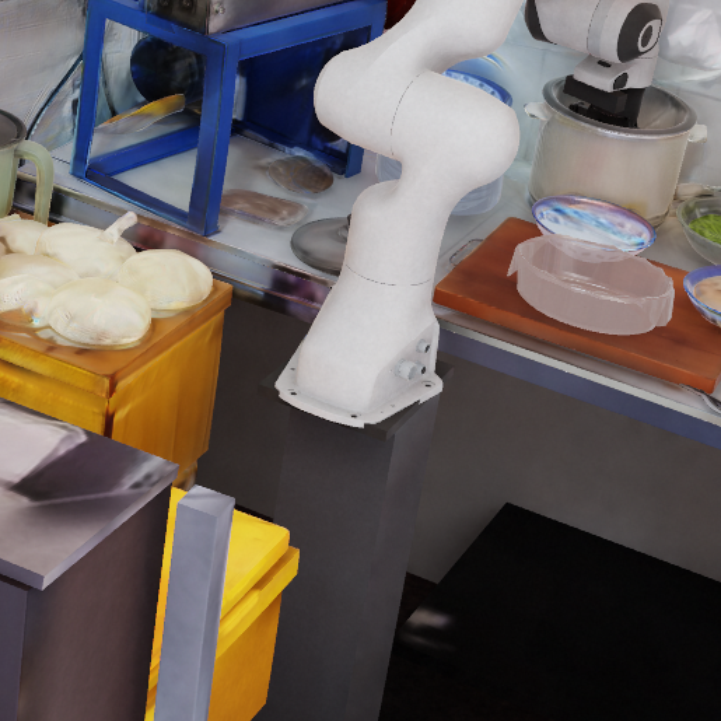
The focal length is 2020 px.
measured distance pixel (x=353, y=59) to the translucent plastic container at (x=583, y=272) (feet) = 1.8
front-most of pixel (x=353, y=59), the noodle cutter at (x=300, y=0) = pixel (x=353, y=59)
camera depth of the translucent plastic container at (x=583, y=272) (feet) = 9.0
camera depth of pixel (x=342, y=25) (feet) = 9.3
